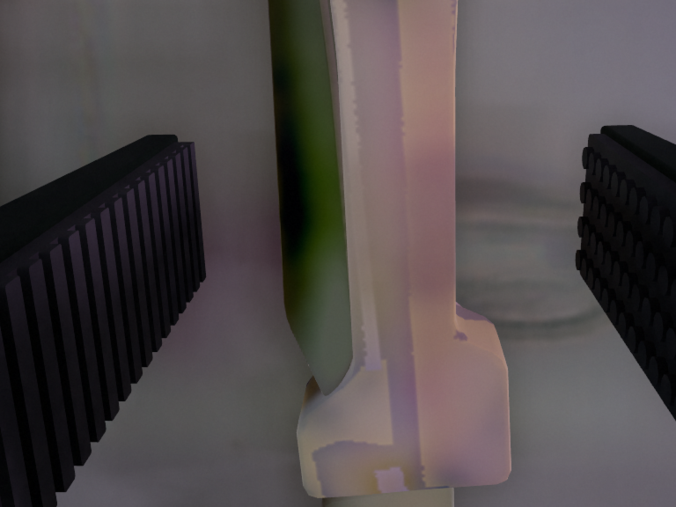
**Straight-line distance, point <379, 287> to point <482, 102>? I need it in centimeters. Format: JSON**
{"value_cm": 3.5}

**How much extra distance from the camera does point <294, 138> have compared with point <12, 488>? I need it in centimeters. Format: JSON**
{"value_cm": 5.9}

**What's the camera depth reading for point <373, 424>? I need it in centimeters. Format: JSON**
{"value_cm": 13.4}

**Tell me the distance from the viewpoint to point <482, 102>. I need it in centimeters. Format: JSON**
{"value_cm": 13.1}

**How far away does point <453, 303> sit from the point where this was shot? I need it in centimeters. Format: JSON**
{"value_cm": 12.7}

